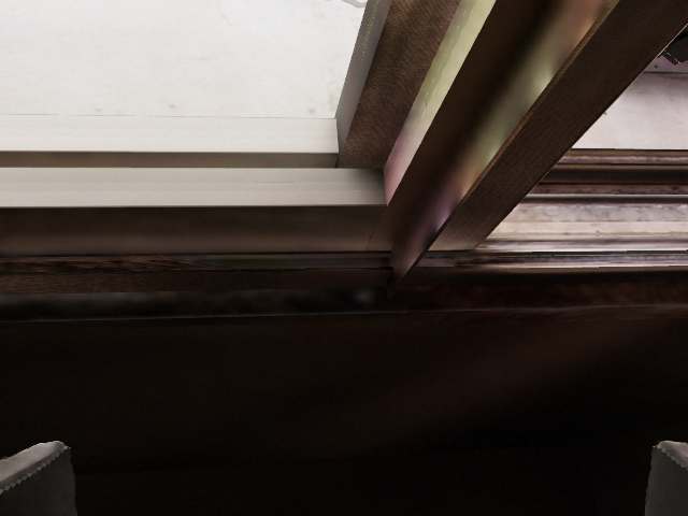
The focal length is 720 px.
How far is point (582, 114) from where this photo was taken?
0.241 meters

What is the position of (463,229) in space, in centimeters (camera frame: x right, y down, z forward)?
(5.6, -1.3, 33.5)

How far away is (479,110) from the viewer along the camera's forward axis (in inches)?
9.12

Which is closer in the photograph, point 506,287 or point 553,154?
point 553,154

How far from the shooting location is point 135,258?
0.335m

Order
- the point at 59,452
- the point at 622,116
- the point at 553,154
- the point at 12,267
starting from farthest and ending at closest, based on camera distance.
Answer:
the point at 622,116
the point at 12,267
the point at 553,154
the point at 59,452

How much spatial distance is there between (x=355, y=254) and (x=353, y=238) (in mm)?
15

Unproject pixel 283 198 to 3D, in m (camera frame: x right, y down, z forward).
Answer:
(-0.025, -0.025, 0.298)

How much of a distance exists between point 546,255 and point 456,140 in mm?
142

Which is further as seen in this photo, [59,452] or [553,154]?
[553,154]

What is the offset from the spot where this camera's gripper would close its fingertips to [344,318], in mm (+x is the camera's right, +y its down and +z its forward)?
(-2, 2, 283)

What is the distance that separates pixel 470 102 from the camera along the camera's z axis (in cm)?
22.9

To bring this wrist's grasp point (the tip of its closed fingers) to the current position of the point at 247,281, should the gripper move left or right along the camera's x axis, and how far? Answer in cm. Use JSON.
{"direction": "left", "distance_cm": 4.9}

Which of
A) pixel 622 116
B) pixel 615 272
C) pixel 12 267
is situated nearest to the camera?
pixel 12 267

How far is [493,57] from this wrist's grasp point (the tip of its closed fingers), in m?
0.147

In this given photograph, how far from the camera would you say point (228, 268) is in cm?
34.3

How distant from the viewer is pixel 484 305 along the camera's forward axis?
1.250 feet

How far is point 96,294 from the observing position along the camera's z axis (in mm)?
351

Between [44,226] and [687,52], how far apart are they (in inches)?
11.67

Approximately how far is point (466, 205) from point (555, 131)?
6.5 centimetres

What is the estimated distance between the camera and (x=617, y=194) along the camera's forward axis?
413 millimetres

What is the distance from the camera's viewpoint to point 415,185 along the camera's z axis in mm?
285

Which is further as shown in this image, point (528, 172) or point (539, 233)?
point (539, 233)

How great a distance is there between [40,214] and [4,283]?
61 mm

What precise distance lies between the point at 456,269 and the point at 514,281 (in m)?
0.044

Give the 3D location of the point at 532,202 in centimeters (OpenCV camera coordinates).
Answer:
(10.5, -3.1, 40.1)
